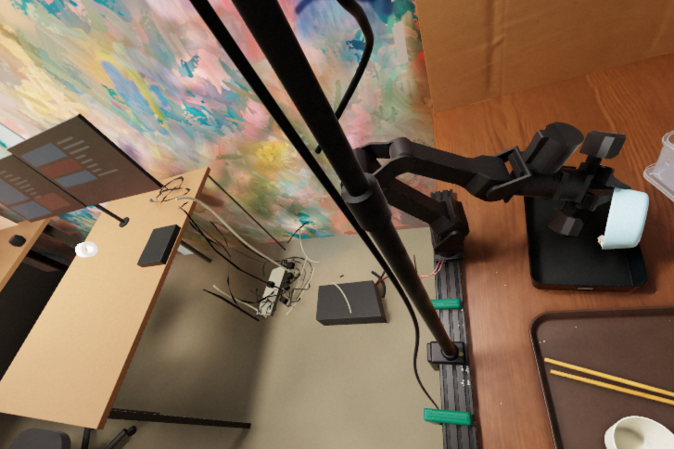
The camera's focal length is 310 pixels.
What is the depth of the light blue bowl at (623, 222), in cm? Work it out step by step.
Physical size ≈ 10.4 cm
Opposite edges: (620, 248), (632, 190)
Apparent size = √((632 − 620)² + (248 − 190)²) = 59 px
Distance from the camera = focal length × physical size / apparent size = 310 × 10.4 / 59 = 54.6 cm
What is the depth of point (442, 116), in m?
1.049
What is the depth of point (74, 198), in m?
1.401
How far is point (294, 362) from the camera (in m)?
1.645
